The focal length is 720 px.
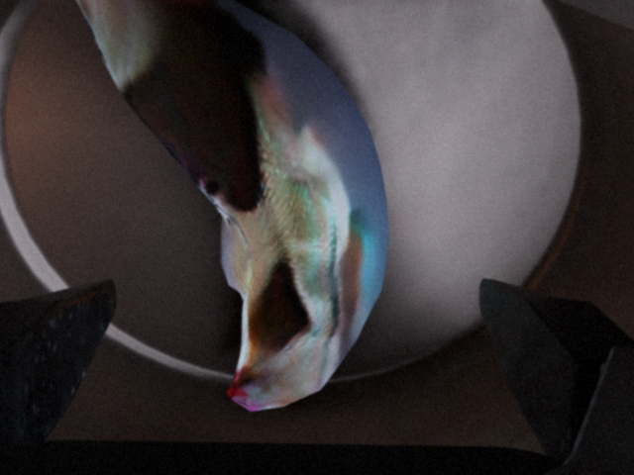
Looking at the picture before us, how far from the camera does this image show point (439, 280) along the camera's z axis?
0.783ft

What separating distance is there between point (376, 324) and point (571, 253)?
0.225ft

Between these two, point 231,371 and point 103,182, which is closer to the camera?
point 103,182

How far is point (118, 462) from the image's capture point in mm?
74

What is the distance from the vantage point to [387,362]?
10.25 inches

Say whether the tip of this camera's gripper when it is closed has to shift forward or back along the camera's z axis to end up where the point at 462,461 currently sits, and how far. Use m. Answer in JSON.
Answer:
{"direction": "back", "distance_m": 0.094}

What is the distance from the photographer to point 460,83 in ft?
0.653

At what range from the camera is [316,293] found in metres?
0.212

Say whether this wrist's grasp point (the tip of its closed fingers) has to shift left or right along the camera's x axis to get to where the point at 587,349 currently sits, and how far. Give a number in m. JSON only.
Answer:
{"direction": "right", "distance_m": 0.045}

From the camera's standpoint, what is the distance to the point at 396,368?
26.2 cm

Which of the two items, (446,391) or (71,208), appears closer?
(71,208)

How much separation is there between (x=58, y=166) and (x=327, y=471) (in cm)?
16.8

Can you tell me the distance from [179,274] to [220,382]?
0.050 metres

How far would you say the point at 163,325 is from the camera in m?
0.250

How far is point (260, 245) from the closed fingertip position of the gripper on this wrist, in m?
0.026

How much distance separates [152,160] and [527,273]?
126 millimetres

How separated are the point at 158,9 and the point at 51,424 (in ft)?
0.281

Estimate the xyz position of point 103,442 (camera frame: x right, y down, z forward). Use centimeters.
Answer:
(-2.3, 2.2, 7.7)

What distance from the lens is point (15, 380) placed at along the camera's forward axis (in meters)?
0.108

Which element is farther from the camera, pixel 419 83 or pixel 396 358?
pixel 396 358

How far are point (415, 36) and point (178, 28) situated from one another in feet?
0.224

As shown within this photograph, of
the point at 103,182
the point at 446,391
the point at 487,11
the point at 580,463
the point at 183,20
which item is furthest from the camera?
the point at 446,391

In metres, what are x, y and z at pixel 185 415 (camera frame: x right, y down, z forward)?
(-0.046, 0.063, 0.253)

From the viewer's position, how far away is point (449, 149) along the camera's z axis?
21.1 cm

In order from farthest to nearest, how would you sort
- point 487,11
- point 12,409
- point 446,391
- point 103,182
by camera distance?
1. point 446,391
2. point 103,182
3. point 487,11
4. point 12,409

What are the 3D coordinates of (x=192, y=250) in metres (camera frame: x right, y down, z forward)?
(-0.040, 0.004, 0.232)

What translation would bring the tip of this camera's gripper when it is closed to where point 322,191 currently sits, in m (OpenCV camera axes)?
(0.006, -0.024, 0.021)
